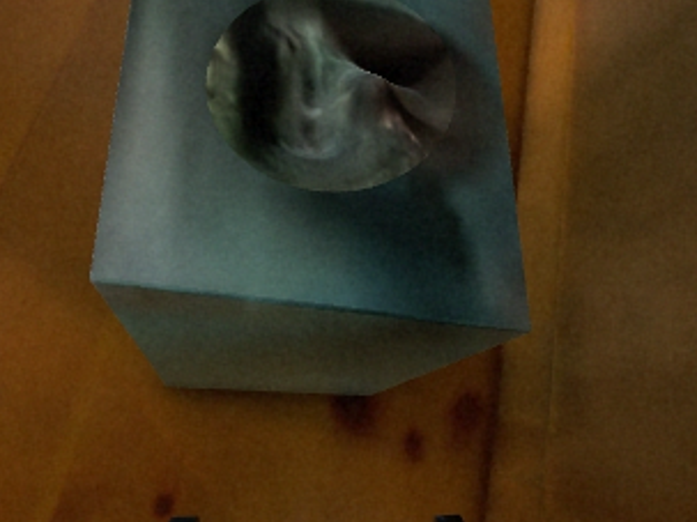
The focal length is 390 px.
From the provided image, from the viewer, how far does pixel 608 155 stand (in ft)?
0.783

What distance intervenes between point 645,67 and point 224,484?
0.312 m

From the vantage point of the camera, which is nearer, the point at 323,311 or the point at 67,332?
the point at 323,311

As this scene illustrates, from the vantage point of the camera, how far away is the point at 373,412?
0.222m

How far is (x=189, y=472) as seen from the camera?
0.591 feet

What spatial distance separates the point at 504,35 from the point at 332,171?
0.331 meters

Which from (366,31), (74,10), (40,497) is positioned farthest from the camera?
(74,10)

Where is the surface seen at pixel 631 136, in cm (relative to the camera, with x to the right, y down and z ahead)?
(14.4, -6.1, 22.9)

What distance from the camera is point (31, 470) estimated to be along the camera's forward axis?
15.8 centimetres

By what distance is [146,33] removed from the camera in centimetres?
9.8

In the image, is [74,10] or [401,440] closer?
[401,440]

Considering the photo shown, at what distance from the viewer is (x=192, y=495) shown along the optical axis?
0.177 meters

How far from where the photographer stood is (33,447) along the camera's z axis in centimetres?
16.2

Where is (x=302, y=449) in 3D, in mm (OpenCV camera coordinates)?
(-27, 105, 202)

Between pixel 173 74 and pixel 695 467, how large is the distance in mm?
207

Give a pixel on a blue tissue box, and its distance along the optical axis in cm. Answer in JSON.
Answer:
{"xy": [309, 65], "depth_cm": 12.2}

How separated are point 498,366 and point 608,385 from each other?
8.0cm

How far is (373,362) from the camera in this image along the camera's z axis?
0.146m
